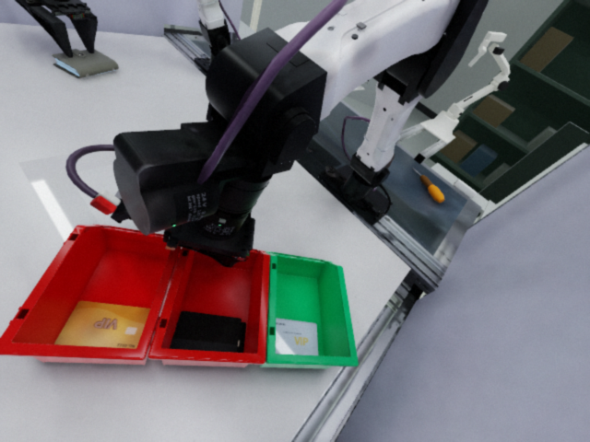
(1) I need to know: is the card holder at pixel (89, 63) nearer the camera than the red plastic bin at pixel (249, 277) is?
Solution: No.
(2) I need to know: is the spot at (67, 155) nearer the camera than the orange screwdriver at pixel (439, 198) is?
Solution: Yes.
(3) I need to know: is the spot at (194, 66) nearer the camera than the green plastic bin at pixel (324, 296) is?
Solution: No.
(4) I need to know: is the spot at (553, 306) nearer the camera than the spot at (484, 237) is?
Solution: Yes.
(5) I need to know: is the spot at (262, 65) nearer the camera than the spot at (455, 268) is?
Solution: Yes.
(6) Q: distance between the spot at (67, 155) and the spot at (444, 290)?
Solution: 0.771 m.
(7) Tell me the distance from the viewpoint to the spot at (444, 290).
Solution: 0.505 m.
